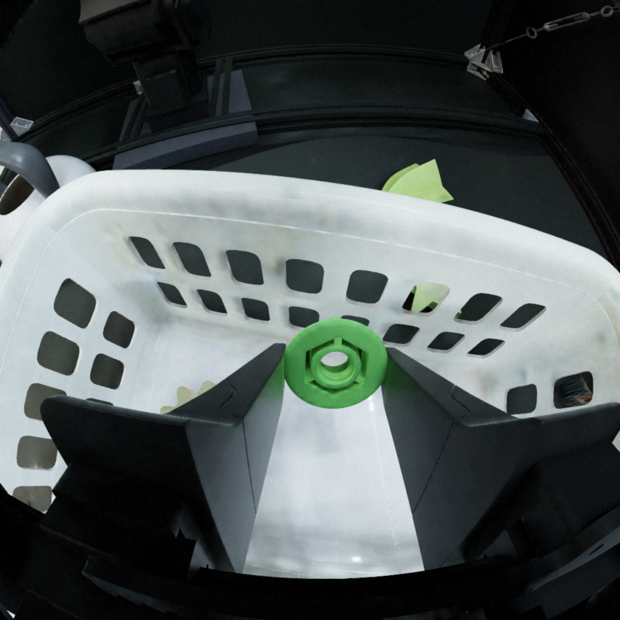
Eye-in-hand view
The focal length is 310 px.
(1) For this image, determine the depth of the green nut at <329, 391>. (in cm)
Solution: I'd say 10.6 cm.
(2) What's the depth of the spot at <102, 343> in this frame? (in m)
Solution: About 0.142 m.
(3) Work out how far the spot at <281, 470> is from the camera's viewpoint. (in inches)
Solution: Around 6.2 in.
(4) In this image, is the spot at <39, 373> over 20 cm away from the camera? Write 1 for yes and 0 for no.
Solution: 0
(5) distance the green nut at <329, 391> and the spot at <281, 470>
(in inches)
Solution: Around 3.3 in, point to point.
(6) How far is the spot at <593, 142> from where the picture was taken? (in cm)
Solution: I'd say 21.4 cm.
